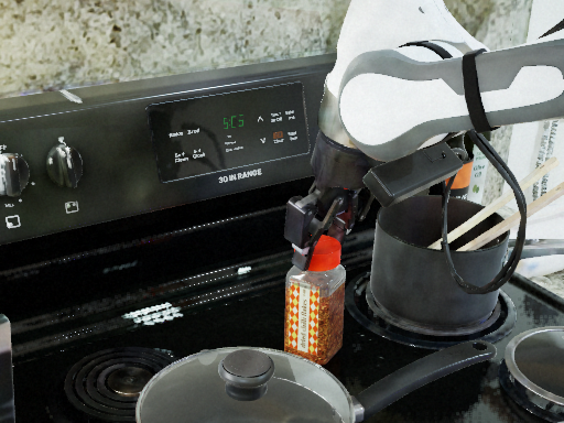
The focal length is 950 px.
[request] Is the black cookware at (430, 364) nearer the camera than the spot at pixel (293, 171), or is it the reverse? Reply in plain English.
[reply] Of the black cookware at (430, 364) and the spot at pixel (293, 171), nearest the camera position is the black cookware at (430, 364).
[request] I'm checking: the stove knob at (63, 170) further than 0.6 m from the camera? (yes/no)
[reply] Yes.
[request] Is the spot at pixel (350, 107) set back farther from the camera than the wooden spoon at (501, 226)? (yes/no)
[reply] No.
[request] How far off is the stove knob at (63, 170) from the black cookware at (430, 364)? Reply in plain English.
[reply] Between the black cookware at (430, 364) and the stove knob at (63, 170), the distance is 0.474 m.
